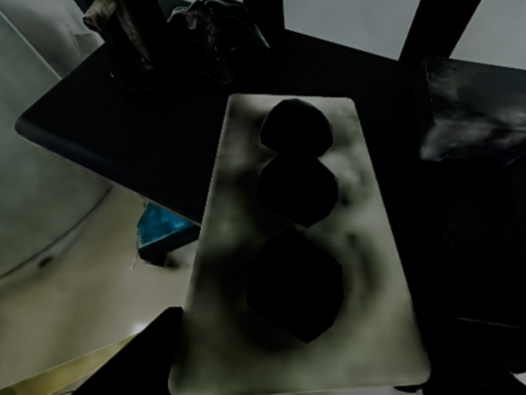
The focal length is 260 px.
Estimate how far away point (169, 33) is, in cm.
24.1
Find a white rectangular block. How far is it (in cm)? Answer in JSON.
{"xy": [276, 240], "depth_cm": 9.9}
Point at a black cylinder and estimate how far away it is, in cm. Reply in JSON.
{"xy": [144, 34], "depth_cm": 22.9}
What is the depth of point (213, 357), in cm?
8.1
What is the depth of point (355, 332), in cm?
8.6
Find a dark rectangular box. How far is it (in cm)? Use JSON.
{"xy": [475, 125], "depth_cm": 18.8}
